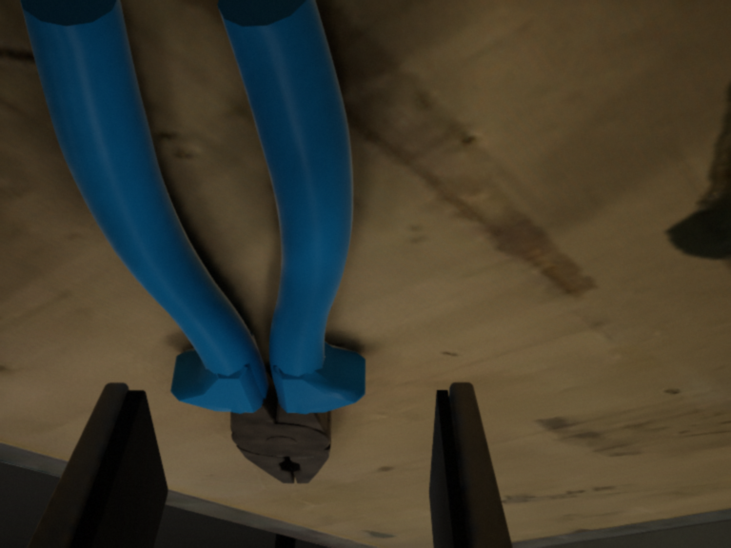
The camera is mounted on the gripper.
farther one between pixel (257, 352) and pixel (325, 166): pixel (257, 352)
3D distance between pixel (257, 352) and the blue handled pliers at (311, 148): 4 inches
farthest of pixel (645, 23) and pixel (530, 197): pixel (530, 197)
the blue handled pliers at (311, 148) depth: 5 inches
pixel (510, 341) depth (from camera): 8 inches
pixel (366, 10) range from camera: 4 inches
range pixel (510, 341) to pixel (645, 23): 4 inches
